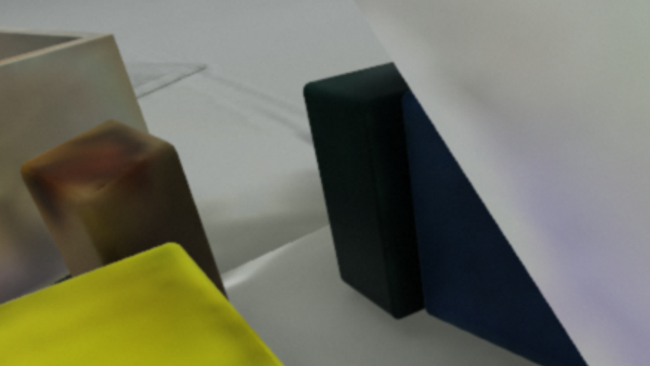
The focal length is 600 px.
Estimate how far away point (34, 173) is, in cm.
10.3
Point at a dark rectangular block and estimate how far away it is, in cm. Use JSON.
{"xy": [344, 107], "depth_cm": 11.7}
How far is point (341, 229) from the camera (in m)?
0.14
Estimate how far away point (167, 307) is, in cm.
7.9
